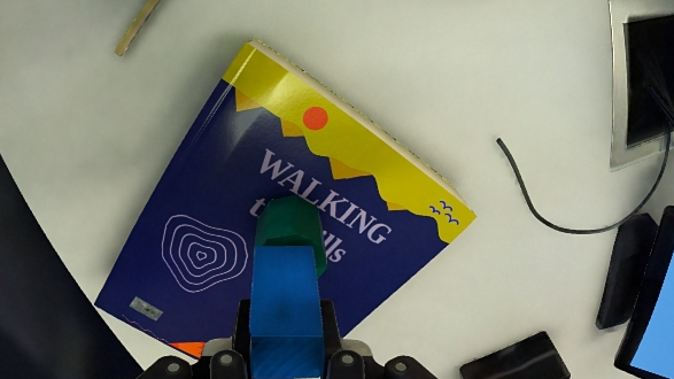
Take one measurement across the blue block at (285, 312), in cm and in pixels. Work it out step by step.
Physical size ≈ 2.9 cm
Opposite edges: (250, 312), (321, 312)
Size in pixels = 321 - 250 = 71 px
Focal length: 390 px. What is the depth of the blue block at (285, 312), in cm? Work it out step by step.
Distance = focal length * physical size / size in pixels = 390 * 2.9 / 71 = 15.9 cm
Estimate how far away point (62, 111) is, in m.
0.25
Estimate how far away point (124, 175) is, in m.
0.28
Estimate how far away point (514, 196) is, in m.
0.29
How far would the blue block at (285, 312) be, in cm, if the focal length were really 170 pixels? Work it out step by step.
Distance = focal length * physical size / size in pixels = 170 * 2.9 / 71 = 6.9 cm
